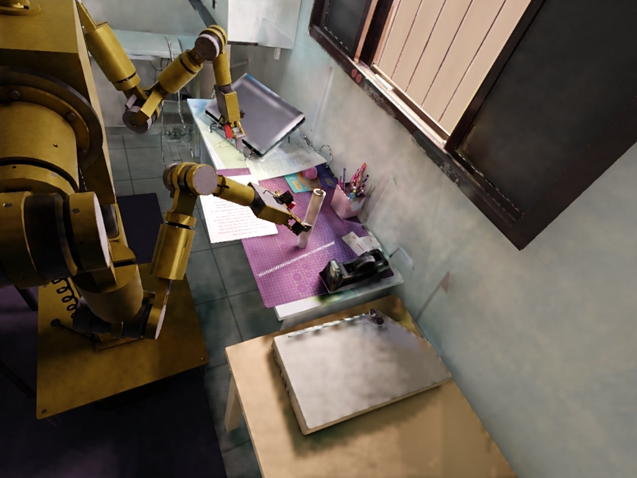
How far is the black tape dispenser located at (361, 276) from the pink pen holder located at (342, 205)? About 302 mm.
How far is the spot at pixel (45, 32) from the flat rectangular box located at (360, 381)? About 922 mm.
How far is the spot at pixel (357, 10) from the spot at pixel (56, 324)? About 1502 mm.
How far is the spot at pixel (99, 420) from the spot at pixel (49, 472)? About 185 mm.
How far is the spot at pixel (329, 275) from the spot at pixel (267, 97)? About 845 mm.
